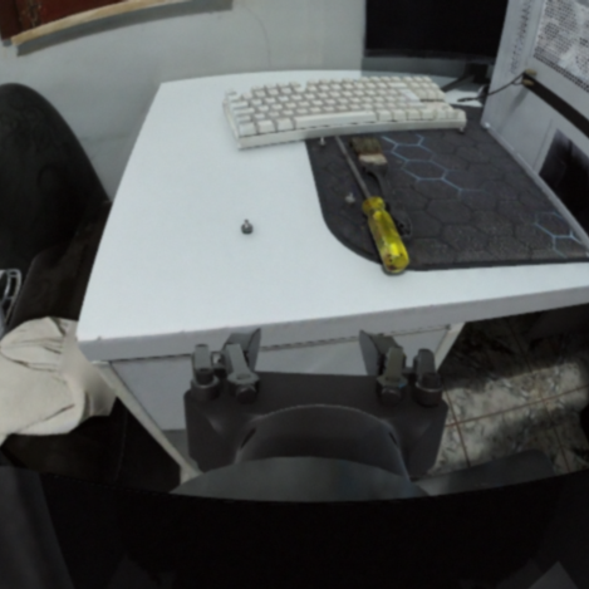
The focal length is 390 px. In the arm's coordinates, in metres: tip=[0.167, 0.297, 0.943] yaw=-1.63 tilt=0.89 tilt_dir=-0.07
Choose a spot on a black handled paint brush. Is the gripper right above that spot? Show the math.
Black handled paint brush: at (377, 161)
Spot straight below the gripper: (290, 514)
Error right in the image ~ 0.084 m
Error up in the image ~ 0.262 m
Image right, in the arm's axes = (cos(yaw), sin(yaw)) = (cos(-1.63), sin(-1.63)) = (-0.059, -0.998)
Image up, in the arm's axes = (-sin(yaw), cos(yaw)) = (0.998, -0.059)
Move = error right * image right + error up * image up = 0.084 * (-0.059, -0.998) + 0.262 * (0.998, -0.059) = (0.257, -0.099) m
Goal = tip + move = (0.167, 0.297) + (0.257, -0.099) = (0.424, 0.198) m
Length of the move = sqrt(0.257**2 + (-0.099)**2) = 0.275 m
Lined up (within 0.02 m)? 0.275 >= 0.02, so no
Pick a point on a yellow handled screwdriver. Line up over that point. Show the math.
Yellow handled screwdriver: at (392, 263)
Spot straight below the gripper: (290, 514)
Error right in the image ~ 0.071 m
Error up in the image ~ 0.088 m
Image right, in the arm's axes = (cos(yaw), sin(yaw)) = (cos(-1.63), sin(-1.63)) = (-0.059, -0.998)
Image up, in the arm's axes = (-sin(yaw), cos(yaw)) = (0.998, -0.059)
Move = error right * image right + error up * image up = 0.071 * (-0.059, -0.998) + 0.088 * (0.998, -0.059) = (0.084, -0.076) m
Goal = tip + move = (0.167, 0.297) + (0.084, -0.076) = (0.251, 0.221) m
Length of the move = sqrt(0.084**2 + (-0.076)**2) = 0.113 m
Already lined up (within 0.02 m)? 0.113 >= 0.02, so no
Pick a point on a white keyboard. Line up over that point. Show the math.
White keyboard: at (329, 99)
Spot straight below the gripper: (290, 514)
Error right in the image ~ 0.035 m
Error up in the image ~ 0.397 m
Image right, in the arm's axes = (cos(yaw), sin(yaw)) = (cos(-1.63), sin(-1.63)) = (-0.059, -0.998)
Image up, in the arm's axes = (-sin(yaw), cos(yaw)) = (0.998, -0.059)
Move = error right * image right + error up * image up = 0.035 * (-0.059, -0.998) + 0.397 * (0.998, -0.059) = (0.394, -0.058) m
Goal = tip + move = (0.167, 0.297) + (0.394, -0.058) = (0.561, 0.239) m
Length of the move = sqrt(0.394**2 + (-0.058)**2) = 0.398 m
Already lined up (within 0.02 m)? 0.398 >= 0.02, so no
